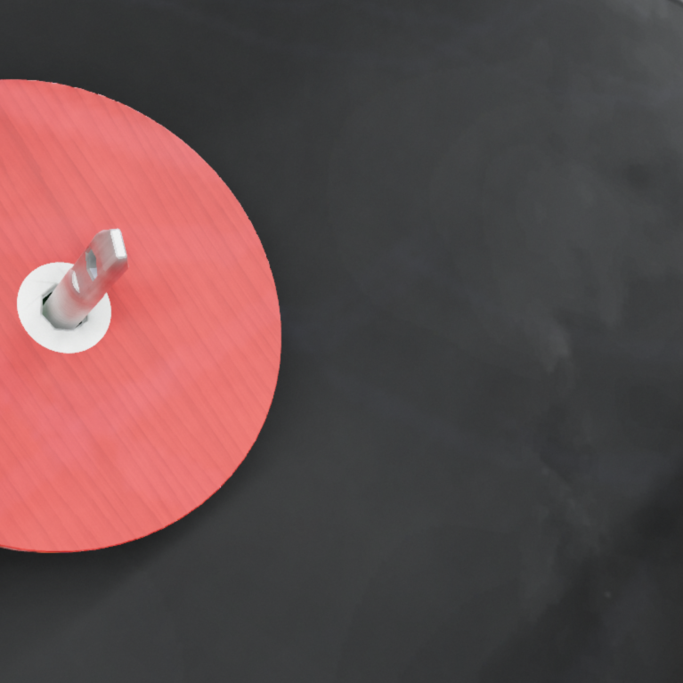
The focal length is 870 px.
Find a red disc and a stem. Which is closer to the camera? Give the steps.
Red disc: pixel (178, 389), depth ≈ 23.2 cm
Stem: pixel (108, 248), depth ≈ 18.1 cm
Compare the depths: 18.1 < 23.2
Answer: stem
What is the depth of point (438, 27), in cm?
36.4
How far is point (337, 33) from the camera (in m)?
0.339
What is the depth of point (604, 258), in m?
0.385
